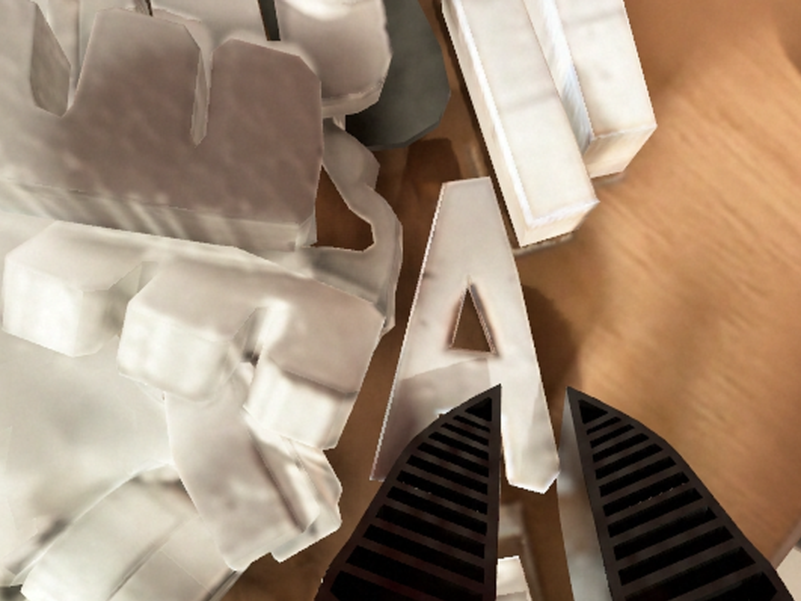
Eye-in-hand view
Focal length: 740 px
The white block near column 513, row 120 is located 6.3 cm from the end effector's fingertips.
